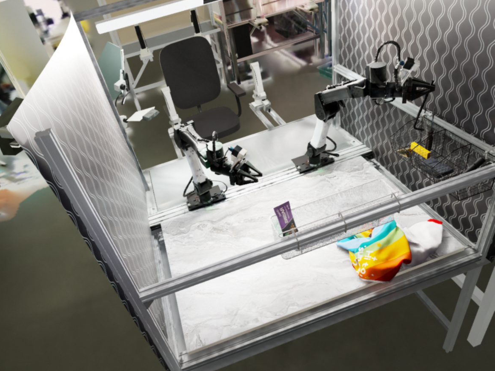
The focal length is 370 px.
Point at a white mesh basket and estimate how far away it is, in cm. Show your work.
Position in the image: (276, 238)
Opposite edges: (274, 239), (398, 195)
Size in pixels = sqrt((398 - 274)^2 + (239 - 195)^2) = 132 px
Actual size ≈ 38.8 cm
Distance = focal length * actual size / size in pixels = 370 * 38.8 / 132 = 108.8 cm
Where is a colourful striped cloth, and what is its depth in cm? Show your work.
Position in the image: (386, 251)
Opposite edges: (352, 266), (443, 231)
Size in pixels = sqrt((443 - 352)^2 + (266 - 231)^2) = 97 px
Actual size ≈ 38.3 cm
Distance = focal length * actual size / size in pixels = 370 * 38.3 / 97 = 146.1 cm
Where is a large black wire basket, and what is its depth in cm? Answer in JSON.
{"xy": [464, 140], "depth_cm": 126.5}
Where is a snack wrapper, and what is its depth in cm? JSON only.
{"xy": [282, 217], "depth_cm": 113.9}
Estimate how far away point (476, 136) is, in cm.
126.3
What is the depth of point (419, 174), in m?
1.63
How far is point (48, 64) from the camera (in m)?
0.92
